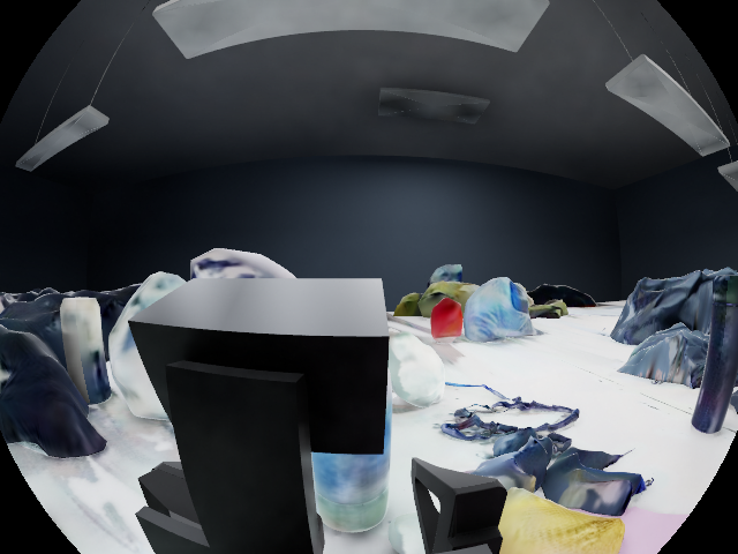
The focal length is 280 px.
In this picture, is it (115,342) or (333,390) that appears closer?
(333,390)

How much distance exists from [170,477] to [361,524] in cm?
17.8

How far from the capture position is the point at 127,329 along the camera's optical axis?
27.2 cm

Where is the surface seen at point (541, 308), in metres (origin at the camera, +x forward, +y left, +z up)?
(1.375, -1.001, -0.184)

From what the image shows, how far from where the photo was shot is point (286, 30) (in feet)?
2.071

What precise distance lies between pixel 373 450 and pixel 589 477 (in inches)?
11.39

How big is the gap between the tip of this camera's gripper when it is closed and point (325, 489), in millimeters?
61

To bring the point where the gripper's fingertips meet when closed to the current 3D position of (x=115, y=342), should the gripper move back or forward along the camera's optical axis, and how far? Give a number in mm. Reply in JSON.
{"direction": "forward", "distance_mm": 126}

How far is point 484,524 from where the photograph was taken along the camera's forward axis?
0.065 meters

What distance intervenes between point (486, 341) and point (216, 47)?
1.444 m

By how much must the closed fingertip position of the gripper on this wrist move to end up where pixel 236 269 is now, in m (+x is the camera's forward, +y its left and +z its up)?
(0.414, 0.267, 0.130)

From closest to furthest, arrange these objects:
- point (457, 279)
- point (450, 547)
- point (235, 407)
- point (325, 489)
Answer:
point (235, 407) → point (450, 547) → point (325, 489) → point (457, 279)

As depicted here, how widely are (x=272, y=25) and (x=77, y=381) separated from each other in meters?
1.077

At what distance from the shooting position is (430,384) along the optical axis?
394 millimetres

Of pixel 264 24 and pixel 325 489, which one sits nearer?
pixel 325 489

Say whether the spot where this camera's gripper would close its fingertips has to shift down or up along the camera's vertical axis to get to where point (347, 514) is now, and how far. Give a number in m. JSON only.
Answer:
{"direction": "down", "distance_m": 0.075}

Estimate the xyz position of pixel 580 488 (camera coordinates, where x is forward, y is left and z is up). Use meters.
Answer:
(0.146, -0.197, -0.197)

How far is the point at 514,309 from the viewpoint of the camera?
906 mm

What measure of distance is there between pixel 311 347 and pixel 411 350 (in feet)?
1.232

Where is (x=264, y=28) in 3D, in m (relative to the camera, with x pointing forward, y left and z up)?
(0.602, 0.347, 0.826)

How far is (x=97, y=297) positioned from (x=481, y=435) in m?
1.053

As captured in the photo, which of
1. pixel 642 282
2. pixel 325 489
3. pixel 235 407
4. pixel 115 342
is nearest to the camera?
pixel 235 407

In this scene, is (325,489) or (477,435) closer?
(325,489)

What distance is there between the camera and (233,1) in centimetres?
45.3

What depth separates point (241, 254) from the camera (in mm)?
595

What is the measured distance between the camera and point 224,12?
485mm

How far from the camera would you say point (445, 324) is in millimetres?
900
